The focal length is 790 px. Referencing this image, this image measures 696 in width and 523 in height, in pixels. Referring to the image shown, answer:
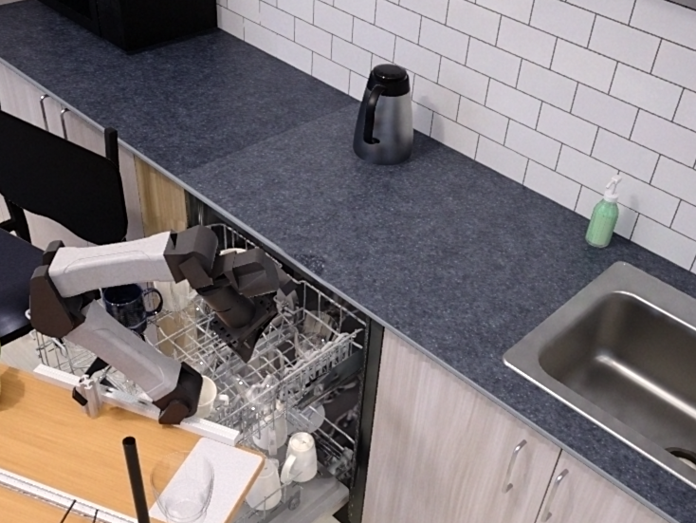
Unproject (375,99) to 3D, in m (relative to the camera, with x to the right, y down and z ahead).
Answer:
(0.063, -0.371, 1.831)

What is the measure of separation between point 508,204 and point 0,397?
3.765 ft

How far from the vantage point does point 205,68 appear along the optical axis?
231.7 centimetres

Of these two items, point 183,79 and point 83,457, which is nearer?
point 83,457

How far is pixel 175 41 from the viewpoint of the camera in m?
2.450

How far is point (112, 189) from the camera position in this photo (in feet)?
6.203

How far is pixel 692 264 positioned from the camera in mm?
1684

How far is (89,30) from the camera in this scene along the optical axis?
2.428m

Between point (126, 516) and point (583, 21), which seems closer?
point (126, 516)

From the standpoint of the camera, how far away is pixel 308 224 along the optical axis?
1.746 m

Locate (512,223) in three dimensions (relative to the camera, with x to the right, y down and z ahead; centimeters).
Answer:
(37.7, -8.7, 179.8)

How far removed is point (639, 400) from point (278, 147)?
3.423 ft

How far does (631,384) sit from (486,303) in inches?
15.34

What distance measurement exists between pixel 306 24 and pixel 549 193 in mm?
861

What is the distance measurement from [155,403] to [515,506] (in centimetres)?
70.5

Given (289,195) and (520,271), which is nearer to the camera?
(520,271)

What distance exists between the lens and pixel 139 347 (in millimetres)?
1341

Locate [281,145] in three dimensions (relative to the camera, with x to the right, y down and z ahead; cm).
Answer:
(-16.5, -28.8, 200.5)

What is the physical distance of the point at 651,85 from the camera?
1.591 meters

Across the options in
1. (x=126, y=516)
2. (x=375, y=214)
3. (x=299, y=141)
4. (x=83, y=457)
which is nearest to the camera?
(x=126, y=516)

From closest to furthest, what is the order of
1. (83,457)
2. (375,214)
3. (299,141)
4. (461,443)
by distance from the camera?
(83,457) < (461,443) < (375,214) < (299,141)

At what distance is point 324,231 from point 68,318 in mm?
635

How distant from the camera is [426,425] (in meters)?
1.602
